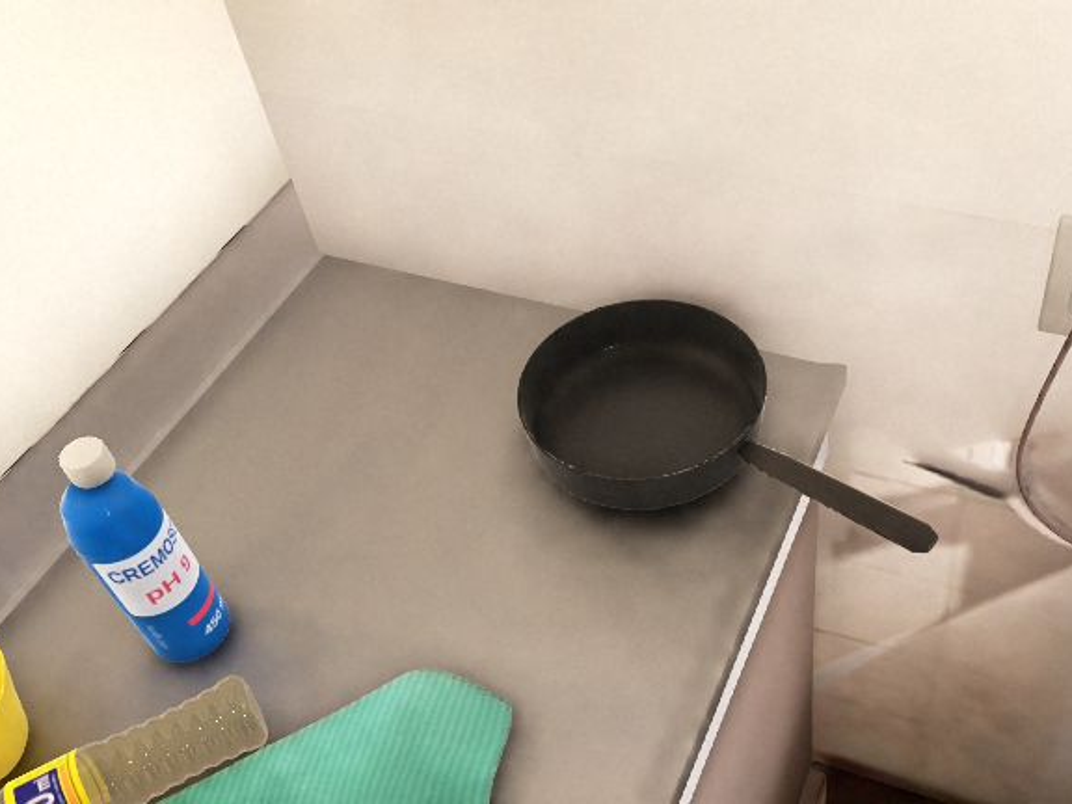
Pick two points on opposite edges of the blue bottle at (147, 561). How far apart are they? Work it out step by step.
Real size ≈ 6.2 cm
Edges: (108, 592), (180, 536)
Size in pixels = √((180 − 108)² + (592 − 536)²) = 91 px
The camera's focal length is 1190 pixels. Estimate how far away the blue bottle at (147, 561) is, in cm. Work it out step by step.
Depth = focal length × real size / size in pixels = 1190 × 6.2 / 91 = 81.1 cm
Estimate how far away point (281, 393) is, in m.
1.130
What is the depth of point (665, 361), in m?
1.118
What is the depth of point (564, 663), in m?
0.909
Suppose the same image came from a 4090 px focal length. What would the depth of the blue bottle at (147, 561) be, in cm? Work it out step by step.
Depth = focal length × real size / size in pixels = 4090 × 6.2 / 91 = 278.7 cm
